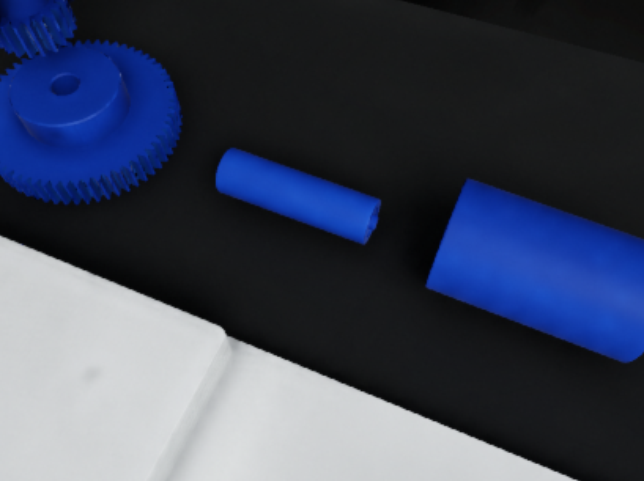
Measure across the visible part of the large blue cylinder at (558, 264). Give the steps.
Physical size: about 3.2 cm
Edge pixels: (535, 329), (576, 215)
Size in the image = sqrt((576 - 535)^2 + (329 - 215)^2) = 121 px
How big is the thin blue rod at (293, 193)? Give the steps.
Physical size: about 5.1 cm
Edge pixels: (217, 167), (376, 223)
Size in the image = sqrt((376 - 217)^2 + (223 - 167)^2) = 169 px
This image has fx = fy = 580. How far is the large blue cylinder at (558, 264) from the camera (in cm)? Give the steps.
Depth = focal length * physical size / size in the image = 580 * 3.2 / 121 = 15.3 cm
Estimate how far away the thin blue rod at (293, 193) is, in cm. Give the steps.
Depth = focal length * physical size / size in the image = 580 * 5.1 / 169 = 17.5 cm
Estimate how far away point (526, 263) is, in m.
0.15
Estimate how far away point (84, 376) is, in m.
0.14
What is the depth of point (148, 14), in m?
0.23
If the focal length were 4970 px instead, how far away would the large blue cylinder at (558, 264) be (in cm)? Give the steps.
Depth = focal length * physical size / size in the image = 4970 * 3.2 / 121 = 131.4 cm
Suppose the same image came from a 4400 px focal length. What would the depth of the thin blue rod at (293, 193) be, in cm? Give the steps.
Depth = focal length * physical size / size in the image = 4400 * 5.1 / 169 = 132.8 cm
